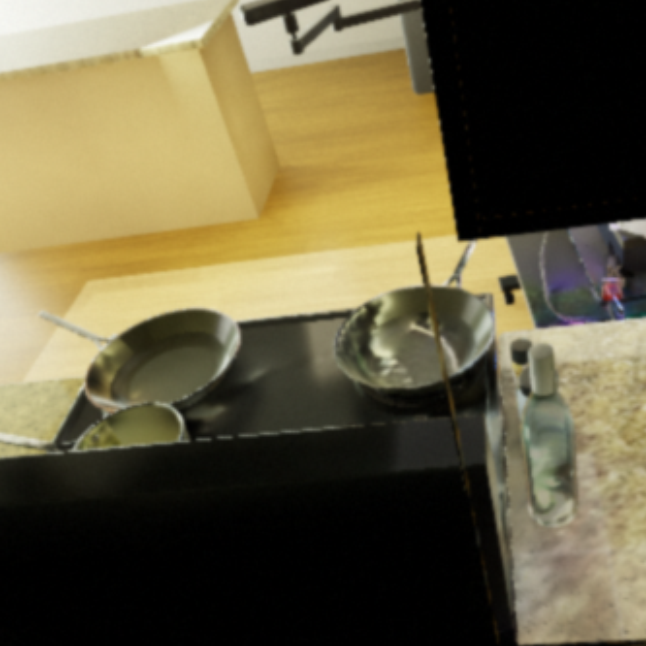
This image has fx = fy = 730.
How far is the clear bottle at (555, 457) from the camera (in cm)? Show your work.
Physical size ≈ 6.5 cm
Endpoints: (524, 460), (575, 456)
Size in pixels = √((575 − 524)² + (460 − 456)²) = 51 px
Depth = focal length × physical size / size in pixels = 730 × 6.5 / 51 = 93.0 cm
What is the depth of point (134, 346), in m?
1.350
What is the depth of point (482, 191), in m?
0.473
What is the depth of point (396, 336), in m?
1.276
